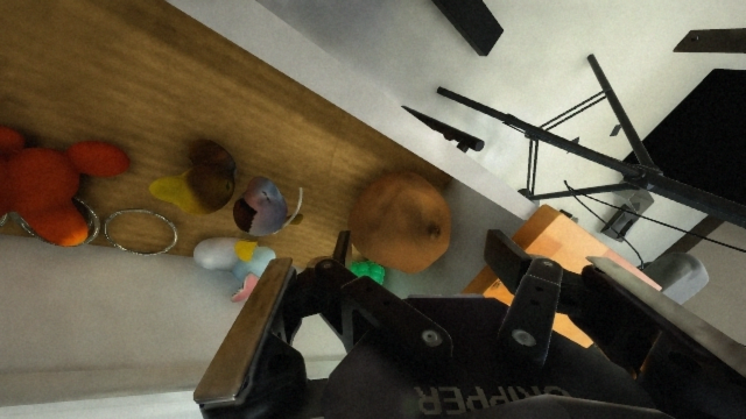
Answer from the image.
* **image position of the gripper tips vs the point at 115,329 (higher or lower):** Higher
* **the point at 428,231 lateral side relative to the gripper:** Right
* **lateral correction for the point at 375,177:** Left by 1 in
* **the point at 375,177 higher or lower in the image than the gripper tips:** Higher
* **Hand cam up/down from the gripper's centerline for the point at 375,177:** Up
